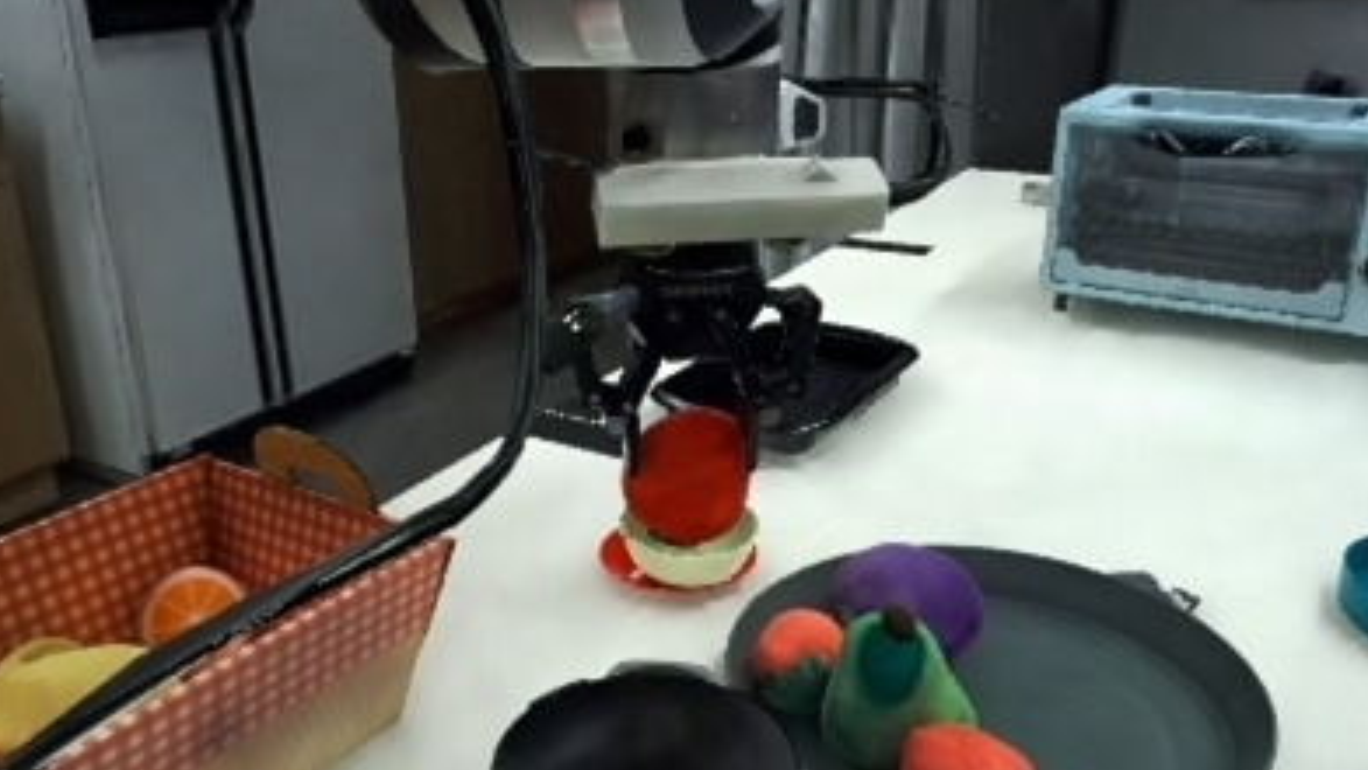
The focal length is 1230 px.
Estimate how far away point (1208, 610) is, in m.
0.700
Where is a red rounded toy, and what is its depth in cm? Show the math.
Location: (708, 502)
Edges: (666, 416), (708, 542)
Size in the image = √((708 − 666)² + (542 − 416)²) = 133 px
Real size ≈ 7.4 cm
Distance = focal length × real size ÷ size in the image = 1230 × 7.4 ÷ 133 = 68.4 cm
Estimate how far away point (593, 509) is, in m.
0.827
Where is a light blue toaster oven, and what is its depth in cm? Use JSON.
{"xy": [1310, 236], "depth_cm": 105.8}
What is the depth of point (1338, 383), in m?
1.037
